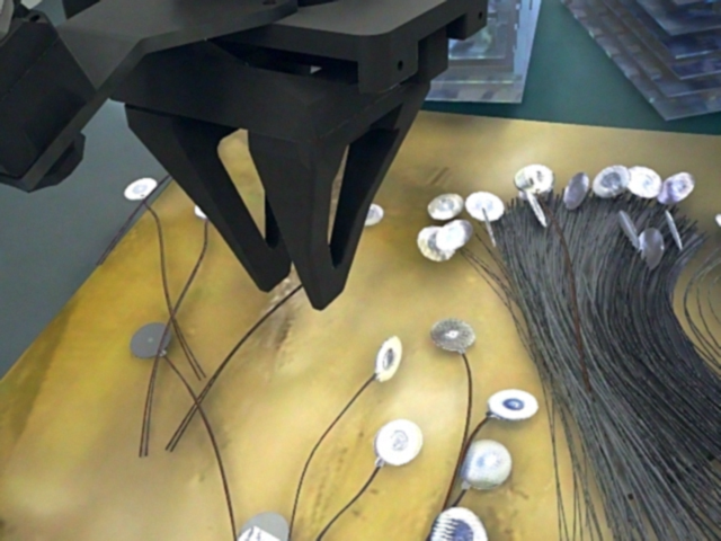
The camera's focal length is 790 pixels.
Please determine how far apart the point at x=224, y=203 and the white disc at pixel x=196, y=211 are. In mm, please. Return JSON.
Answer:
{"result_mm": 122}
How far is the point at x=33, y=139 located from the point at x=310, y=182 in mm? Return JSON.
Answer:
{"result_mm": 72}
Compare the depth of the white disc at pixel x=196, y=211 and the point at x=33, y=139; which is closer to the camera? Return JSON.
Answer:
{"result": "point at x=33, y=139"}
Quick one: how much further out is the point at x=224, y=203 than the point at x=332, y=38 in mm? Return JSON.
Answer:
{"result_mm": 64}
